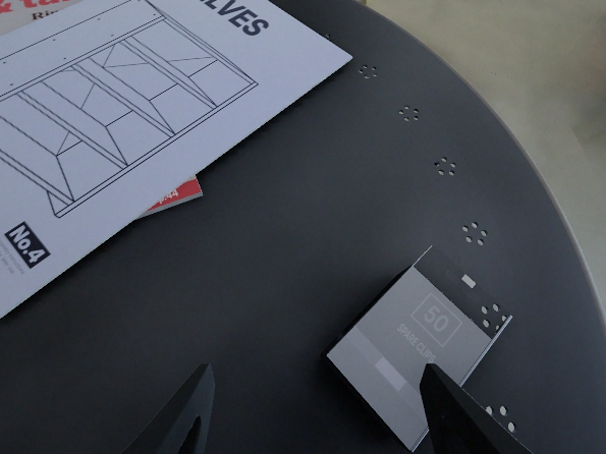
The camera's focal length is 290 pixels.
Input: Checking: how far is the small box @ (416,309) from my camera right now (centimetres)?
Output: around 14.8 cm
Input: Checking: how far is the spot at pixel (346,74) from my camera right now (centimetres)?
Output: around 24.8 cm
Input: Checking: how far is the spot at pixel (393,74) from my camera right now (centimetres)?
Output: around 25.1 cm
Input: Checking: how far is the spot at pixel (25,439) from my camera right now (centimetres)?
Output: around 13.4 cm
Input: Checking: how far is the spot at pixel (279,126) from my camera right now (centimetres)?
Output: around 22.1 cm
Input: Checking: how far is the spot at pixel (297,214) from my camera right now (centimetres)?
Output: around 19.1 cm
